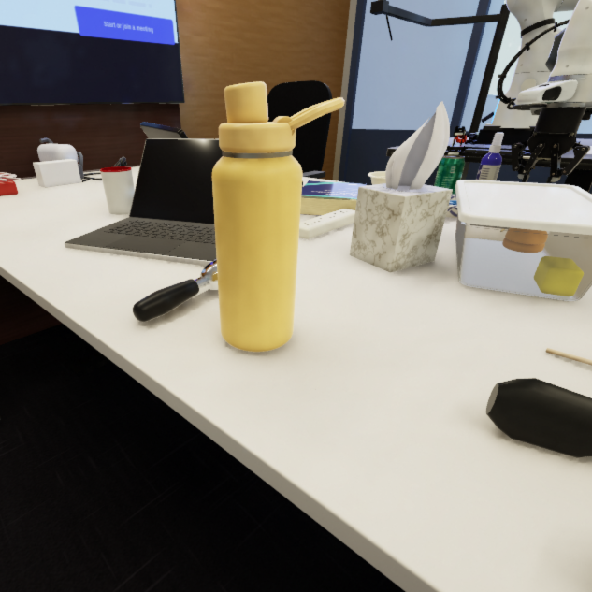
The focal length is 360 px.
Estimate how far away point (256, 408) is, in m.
0.339
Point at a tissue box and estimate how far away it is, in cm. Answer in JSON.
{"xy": [392, 218], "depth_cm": 58.2}
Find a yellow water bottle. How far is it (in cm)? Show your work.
Location: (270, 246)
Endpoints: (233, 346), (280, 116)
Apparent size = sqrt((280 - 233)^2 + (346 - 116)^2) = 235 px
Real size ≈ 23.3 cm
Distance = focal length * real size / apparent size = 360 * 23.3 / 235 = 35.7 cm
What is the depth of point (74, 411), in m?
1.381
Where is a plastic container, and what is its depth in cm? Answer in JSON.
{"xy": [479, 252], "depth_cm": 52.0}
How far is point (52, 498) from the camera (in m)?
1.066
